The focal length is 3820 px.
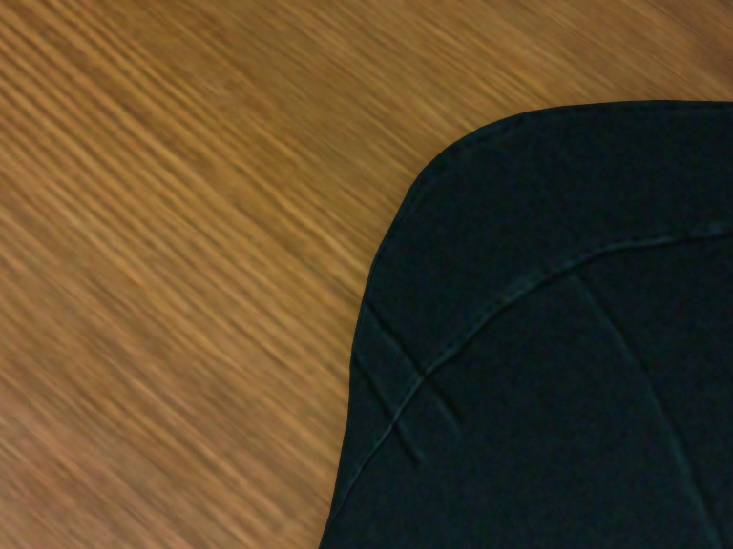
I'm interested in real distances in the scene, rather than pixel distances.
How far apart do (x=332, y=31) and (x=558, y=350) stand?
0.298 feet

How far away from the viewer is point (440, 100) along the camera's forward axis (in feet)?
2.014

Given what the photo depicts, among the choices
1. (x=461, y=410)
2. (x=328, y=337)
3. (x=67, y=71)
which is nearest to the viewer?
(x=461, y=410)

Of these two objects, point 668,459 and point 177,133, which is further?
point 177,133

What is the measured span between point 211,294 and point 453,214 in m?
0.040

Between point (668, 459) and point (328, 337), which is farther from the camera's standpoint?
point (328, 337)

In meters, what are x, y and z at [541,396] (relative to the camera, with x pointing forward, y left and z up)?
(0.549, -0.025, -0.018)

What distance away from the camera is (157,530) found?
22.25 inches

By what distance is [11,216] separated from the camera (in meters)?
0.605

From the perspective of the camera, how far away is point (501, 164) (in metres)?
0.597

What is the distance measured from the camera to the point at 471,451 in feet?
1.764

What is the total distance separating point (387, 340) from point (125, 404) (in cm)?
4.6

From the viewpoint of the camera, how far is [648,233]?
0.579 m

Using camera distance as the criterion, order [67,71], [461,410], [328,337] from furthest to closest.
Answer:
[67,71] → [328,337] → [461,410]

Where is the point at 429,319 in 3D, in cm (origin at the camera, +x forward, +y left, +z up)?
(56.2, -0.9, -0.7)

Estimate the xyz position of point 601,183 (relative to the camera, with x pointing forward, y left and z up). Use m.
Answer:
(0.590, -0.036, 0.014)

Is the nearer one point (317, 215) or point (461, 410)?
point (461, 410)

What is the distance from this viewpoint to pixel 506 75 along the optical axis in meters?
0.616

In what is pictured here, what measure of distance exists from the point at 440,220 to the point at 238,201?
0.120ft

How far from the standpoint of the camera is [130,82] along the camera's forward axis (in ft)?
2.037

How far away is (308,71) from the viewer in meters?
0.620

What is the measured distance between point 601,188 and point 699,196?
1.5 cm
